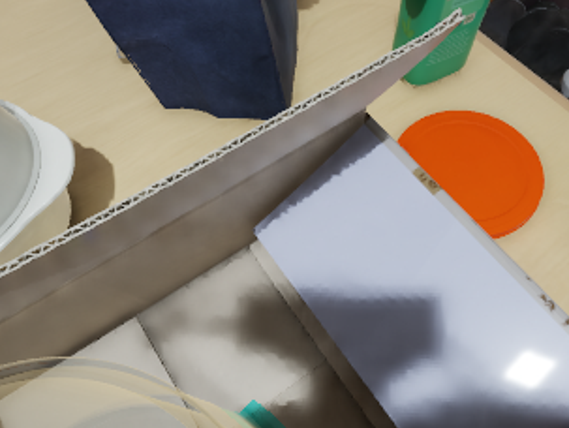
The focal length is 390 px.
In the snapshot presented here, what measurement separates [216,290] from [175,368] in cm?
7.8

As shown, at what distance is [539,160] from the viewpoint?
40.0 centimetres

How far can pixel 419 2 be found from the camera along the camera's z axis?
15.95 inches

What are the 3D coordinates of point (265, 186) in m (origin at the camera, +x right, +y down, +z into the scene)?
(-0.013, -0.018, 0.338)

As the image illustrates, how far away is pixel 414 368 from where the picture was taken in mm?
265

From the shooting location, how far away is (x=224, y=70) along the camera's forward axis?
1.408 feet

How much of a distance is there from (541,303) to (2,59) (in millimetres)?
661

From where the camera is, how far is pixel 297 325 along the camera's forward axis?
34.6cm

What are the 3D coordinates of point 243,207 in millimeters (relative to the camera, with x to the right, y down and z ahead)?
(-32, 0, 341)

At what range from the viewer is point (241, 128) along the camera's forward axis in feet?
1.549

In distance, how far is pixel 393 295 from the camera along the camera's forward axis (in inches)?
11.29

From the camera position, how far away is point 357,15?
1.801 feet

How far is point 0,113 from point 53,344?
0.195 metres

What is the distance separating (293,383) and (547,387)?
0.189m

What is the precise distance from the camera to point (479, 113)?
438mm

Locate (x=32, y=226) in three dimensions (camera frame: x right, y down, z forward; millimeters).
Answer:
(-215, 17, 365)

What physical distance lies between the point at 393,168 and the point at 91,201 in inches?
12.42
